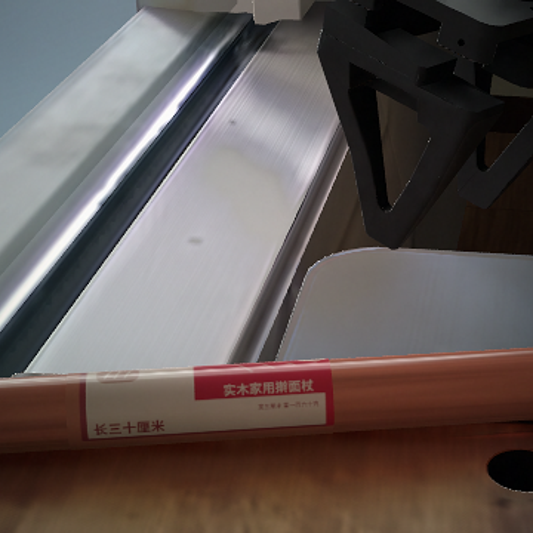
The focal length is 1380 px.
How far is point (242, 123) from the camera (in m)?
1.026
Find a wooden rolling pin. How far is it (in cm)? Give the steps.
Position in the image: (188, 397)
Edge pixels: (216, 365), (221, 439)
Apparent span = √((221 − 216)² + (439 − 365)²) = 74 px
Actual span ≈ 3.1 cm
Distance = focal length × actual span ÷ apparent span = 1380 × 3.1 ÷ 74 = 57.8 cm
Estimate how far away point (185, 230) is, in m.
0.849
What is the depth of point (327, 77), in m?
0.479
